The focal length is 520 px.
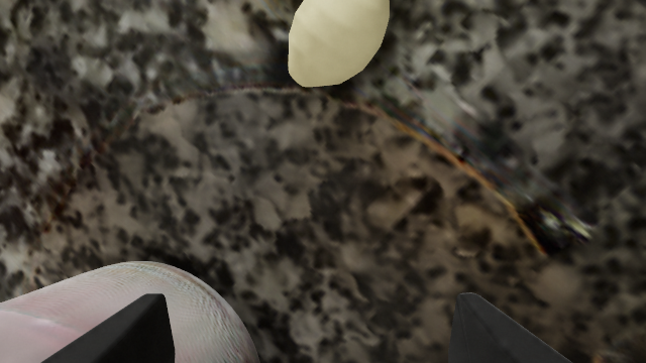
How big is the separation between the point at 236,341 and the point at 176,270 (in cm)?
3.2

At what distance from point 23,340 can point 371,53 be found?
4.18 inches

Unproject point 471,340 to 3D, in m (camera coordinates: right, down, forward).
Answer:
(0.021, 0.022, 0.072)

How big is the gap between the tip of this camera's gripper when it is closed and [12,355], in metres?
0.069

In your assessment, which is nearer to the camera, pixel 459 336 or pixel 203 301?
pixel 459 336

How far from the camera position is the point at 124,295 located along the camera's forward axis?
14.8 cm

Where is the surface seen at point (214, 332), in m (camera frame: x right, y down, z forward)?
(-0.033, 0.046, 0.159)

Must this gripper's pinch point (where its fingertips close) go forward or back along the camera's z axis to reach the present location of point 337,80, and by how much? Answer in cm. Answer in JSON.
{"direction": "forward", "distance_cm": 5.4}

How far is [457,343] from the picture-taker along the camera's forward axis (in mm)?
80

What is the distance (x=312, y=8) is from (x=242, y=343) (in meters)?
0.106

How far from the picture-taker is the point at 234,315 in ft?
0.573

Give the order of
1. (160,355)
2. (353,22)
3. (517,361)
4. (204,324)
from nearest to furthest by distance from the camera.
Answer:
1. (517,361)
2. (160,355)
3. (353,22)
4. (204,324)

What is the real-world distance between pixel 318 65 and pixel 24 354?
94mm

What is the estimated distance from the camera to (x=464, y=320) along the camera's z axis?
0.076m

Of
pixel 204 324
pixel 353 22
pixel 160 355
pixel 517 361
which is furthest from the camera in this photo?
pixel 204 324

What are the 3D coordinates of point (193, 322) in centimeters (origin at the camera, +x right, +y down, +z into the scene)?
(-3.8, 4.2, 15.4)

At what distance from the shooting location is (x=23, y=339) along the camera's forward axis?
0.379ft

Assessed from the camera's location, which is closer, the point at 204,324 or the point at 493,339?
the point at 493,339

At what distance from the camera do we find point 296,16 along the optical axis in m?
0.135

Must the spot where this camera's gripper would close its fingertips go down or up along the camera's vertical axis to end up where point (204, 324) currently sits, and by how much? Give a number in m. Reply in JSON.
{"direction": "down", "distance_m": 0.020}

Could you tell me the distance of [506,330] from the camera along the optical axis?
6.5 cm

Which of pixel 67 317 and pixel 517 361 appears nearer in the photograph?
pixel 517 361

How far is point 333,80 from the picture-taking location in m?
0.138

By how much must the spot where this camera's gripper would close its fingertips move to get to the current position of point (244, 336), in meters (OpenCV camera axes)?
(-0.024, 0.028, 0.089)

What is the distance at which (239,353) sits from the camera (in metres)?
0.165

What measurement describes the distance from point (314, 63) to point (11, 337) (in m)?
0.094
